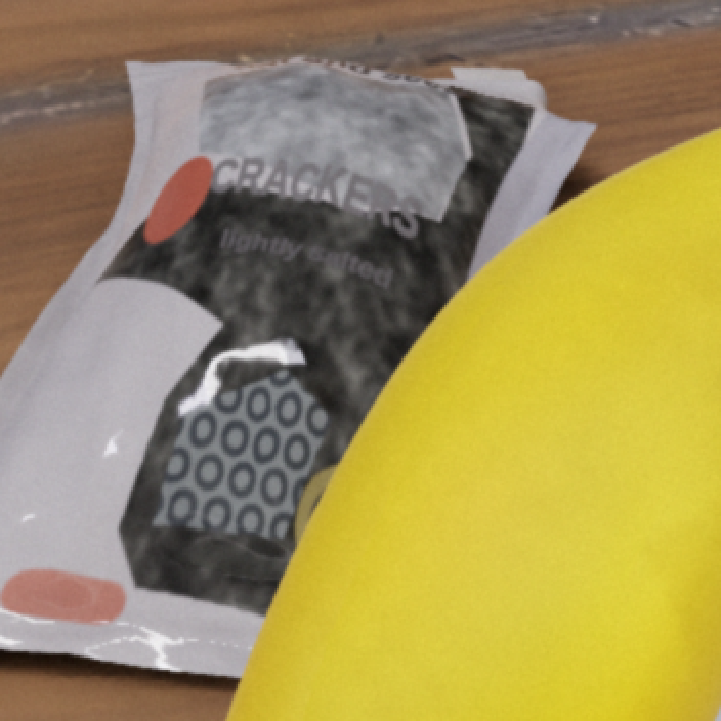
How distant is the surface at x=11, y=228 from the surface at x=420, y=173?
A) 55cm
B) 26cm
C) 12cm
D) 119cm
C
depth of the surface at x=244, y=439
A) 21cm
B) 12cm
A
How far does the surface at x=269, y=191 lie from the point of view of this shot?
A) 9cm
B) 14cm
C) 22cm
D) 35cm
C
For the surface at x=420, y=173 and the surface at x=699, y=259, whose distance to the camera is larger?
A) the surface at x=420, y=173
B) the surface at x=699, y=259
A
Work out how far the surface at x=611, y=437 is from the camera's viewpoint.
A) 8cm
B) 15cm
A
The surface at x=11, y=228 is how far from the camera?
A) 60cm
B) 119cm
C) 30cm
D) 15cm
C
